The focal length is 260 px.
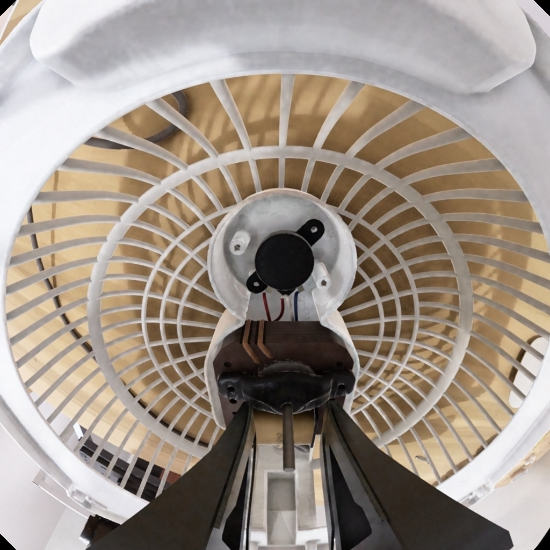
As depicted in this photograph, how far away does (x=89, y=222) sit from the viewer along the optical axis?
65 mm

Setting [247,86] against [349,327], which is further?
[349,327]

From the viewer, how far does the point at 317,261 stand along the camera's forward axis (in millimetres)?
115

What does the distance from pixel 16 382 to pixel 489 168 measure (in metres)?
0.153

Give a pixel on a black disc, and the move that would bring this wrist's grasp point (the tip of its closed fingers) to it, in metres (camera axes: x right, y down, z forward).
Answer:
[288, 265], offset (0.000, -0.058, 0.008)

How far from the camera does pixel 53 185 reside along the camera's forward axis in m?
0.118

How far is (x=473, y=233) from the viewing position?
0.361 ft

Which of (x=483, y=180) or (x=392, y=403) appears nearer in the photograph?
(x=483, y=180)

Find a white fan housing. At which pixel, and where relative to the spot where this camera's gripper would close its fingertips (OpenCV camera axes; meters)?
(436, 58), offset (0.016, -0.083, -0.071)

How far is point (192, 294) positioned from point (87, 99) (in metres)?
0.116

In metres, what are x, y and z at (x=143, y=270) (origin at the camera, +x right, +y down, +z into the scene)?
(-0.074, -0.002, 0.133)

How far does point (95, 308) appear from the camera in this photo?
3.79 inches

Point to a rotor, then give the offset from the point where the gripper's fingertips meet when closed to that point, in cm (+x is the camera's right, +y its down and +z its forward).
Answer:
(297, 384), offset (0.3, -1.4, 0.0)

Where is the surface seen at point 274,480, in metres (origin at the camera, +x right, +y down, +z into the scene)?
(-0.001, 0.144, 0.143)

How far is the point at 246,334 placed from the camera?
0.100 m

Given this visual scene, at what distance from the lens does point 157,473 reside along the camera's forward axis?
0.900ft

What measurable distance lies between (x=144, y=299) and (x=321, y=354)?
8.6 centimetres

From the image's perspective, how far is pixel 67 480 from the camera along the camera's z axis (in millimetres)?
77

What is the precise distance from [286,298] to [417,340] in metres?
0.090
